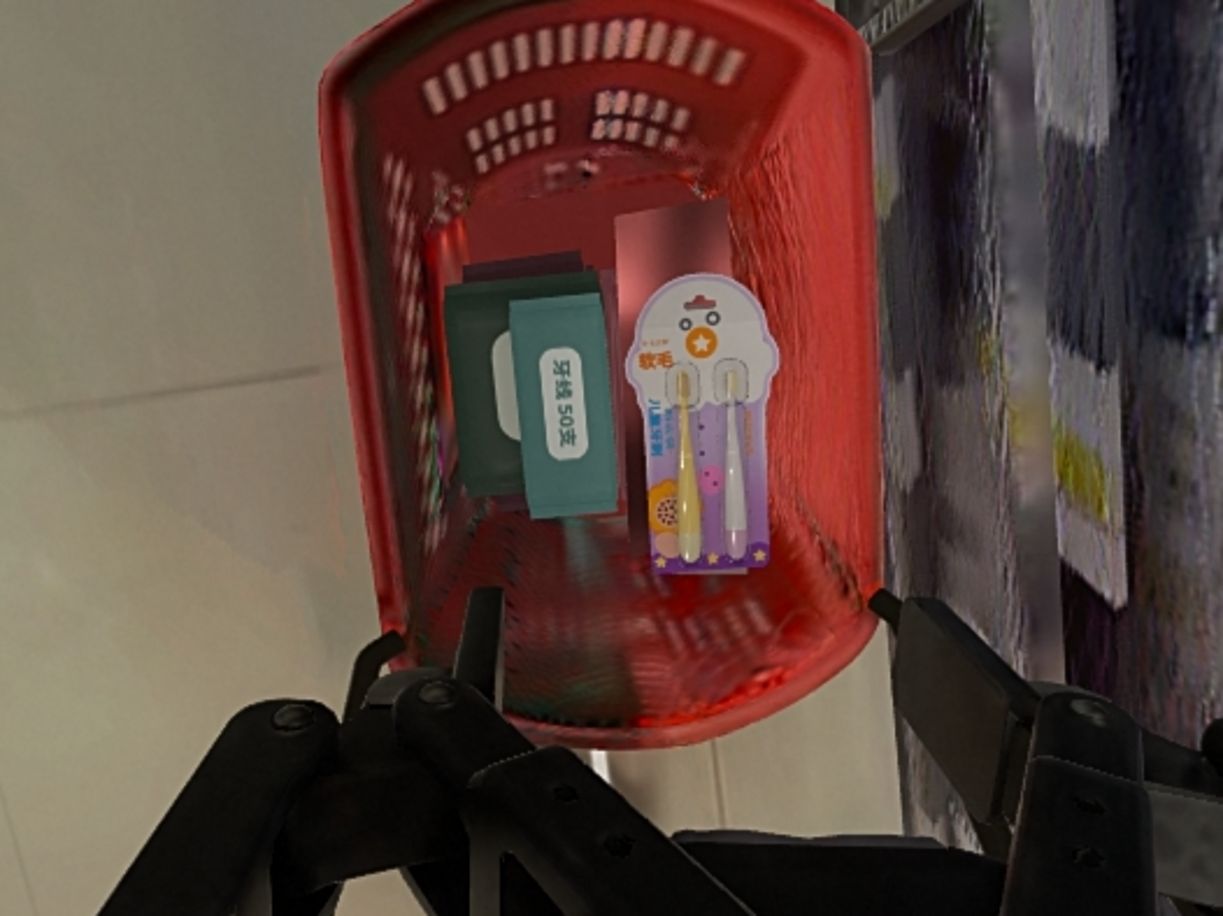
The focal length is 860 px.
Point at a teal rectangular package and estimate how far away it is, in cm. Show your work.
Location: (570, 340)
Opposite edges: (554, 297), (575, 515)
Apparent size = √((575 - 554)² + (515 - 297)²) = 219 px
Physical size ≈ 17.0 cm
Depth = focal length × physical size / apparent size = 860 × 17.0 / 219 = 66.8 cm
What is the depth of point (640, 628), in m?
0.669
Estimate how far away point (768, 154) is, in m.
0.632
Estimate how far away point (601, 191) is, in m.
0.822
